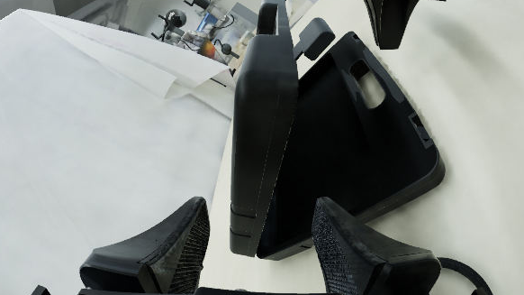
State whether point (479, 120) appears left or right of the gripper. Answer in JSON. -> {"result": "right"}
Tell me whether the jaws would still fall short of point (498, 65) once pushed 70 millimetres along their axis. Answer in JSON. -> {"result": false}
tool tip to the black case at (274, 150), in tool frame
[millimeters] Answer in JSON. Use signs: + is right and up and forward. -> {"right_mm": 7, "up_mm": 30, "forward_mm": 12}
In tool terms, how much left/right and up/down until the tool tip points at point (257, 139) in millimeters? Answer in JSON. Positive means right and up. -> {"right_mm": -2, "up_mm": 36}
